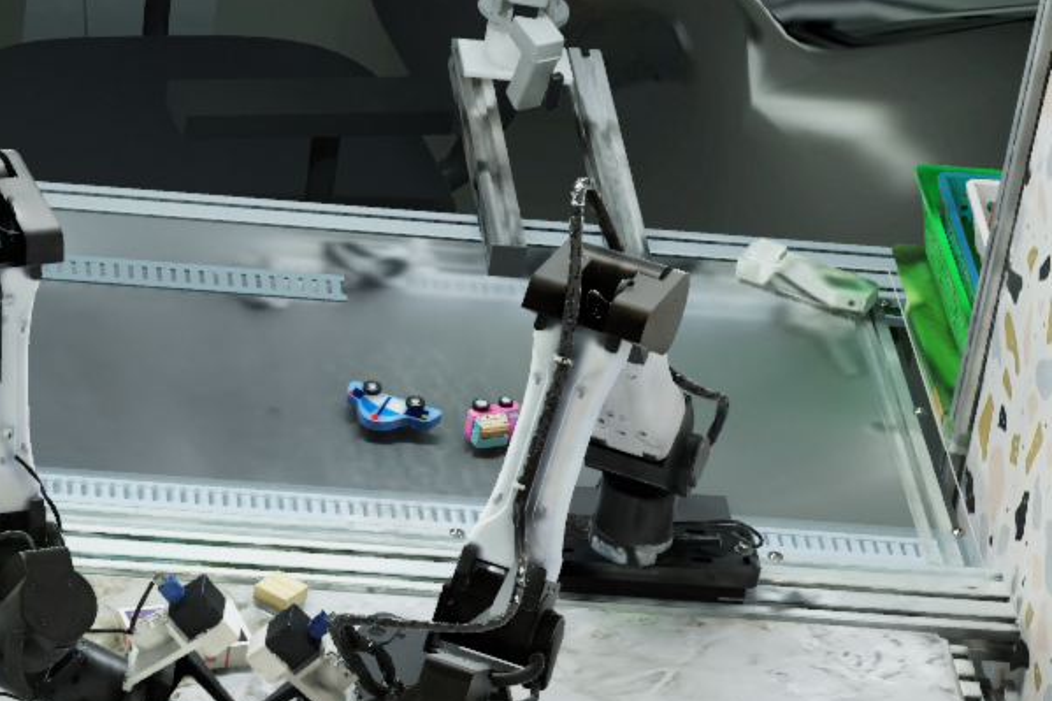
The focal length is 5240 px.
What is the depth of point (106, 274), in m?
4.384
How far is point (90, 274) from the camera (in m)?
4.384
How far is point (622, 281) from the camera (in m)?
3.700
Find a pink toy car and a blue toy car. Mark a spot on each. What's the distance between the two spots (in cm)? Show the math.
Pink toy car: at (501, 422), depth ≈ 421.2 cm
Blue toy car: at (387, 419), depth ≈ 420.8 cm
Offset across the image ≈ 9.2 cm
Depth offset = 421.2 − 420.8 = 0.4 cm
Total distance = √(offset across the image² + depth offset²) = √(9.2² + 0.4²) = 9.2 cm
